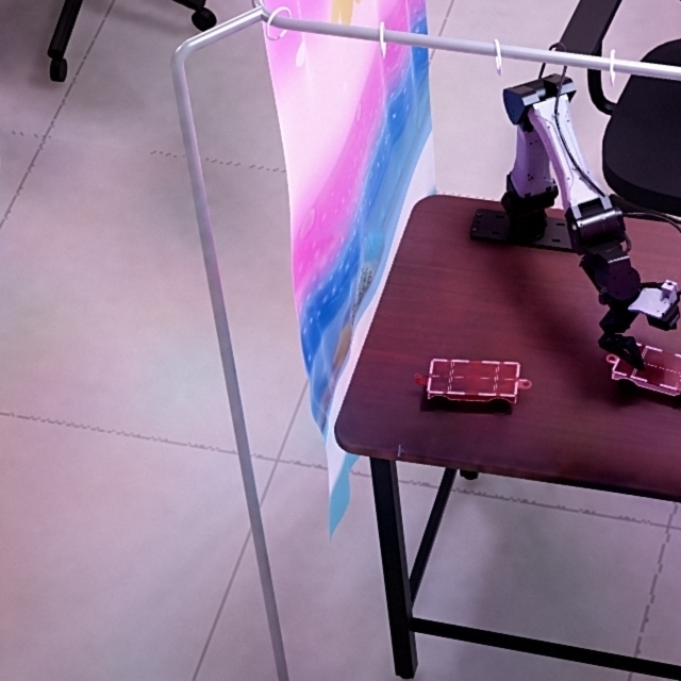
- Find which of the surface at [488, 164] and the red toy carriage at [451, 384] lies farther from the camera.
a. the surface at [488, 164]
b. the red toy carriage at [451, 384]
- a. the surface at [488, 164]
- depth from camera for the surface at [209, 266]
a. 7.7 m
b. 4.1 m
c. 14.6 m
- b. 4.1 m
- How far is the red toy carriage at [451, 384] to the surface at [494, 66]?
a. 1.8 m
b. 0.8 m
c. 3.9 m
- a. 1.8 m
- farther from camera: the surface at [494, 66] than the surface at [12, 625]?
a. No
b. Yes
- b. Yes
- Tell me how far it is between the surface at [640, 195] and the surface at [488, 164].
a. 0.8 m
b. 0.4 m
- a. 0.8 m
